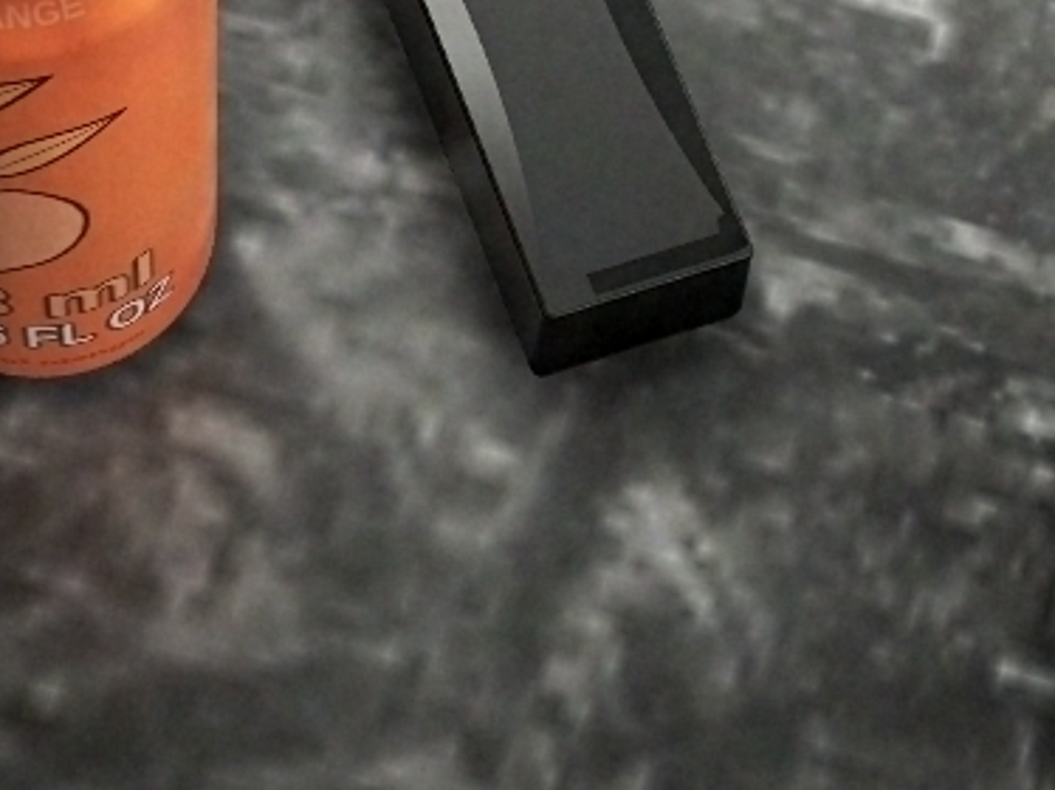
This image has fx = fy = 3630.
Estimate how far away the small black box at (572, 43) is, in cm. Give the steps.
Physical span ~ 4.9 cm
Edge pixels: (426, 102), (653, 12)
Span in pixels = sqrt((653 - 426)**2 + (102 - 12)**2) = 244 px
Distance = focal length * physical span / span in pixels = 3630 * 4.9 / 244 = 72.9 cm
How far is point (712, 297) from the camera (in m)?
0.700
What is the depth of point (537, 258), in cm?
68.5
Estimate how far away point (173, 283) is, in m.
0.676
